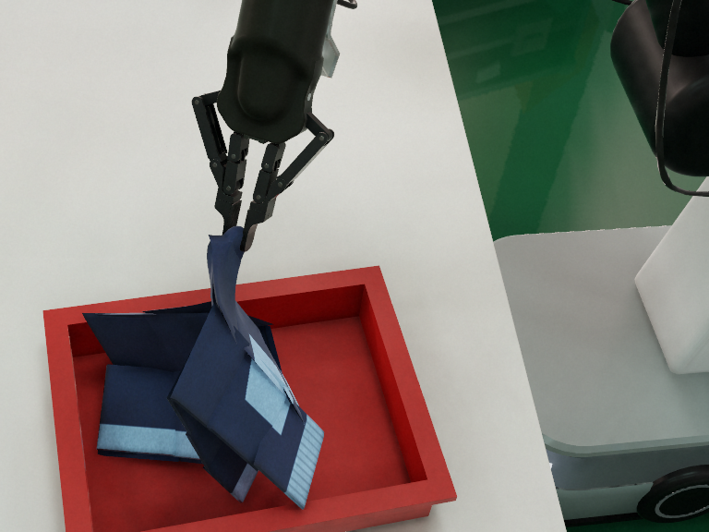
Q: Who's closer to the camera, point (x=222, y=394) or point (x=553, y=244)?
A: point (x=222, y=394)
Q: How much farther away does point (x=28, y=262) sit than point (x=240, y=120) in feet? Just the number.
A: 1.1
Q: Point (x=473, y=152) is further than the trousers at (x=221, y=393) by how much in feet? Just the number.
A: 5.1
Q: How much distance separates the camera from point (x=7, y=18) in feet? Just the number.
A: 4.9
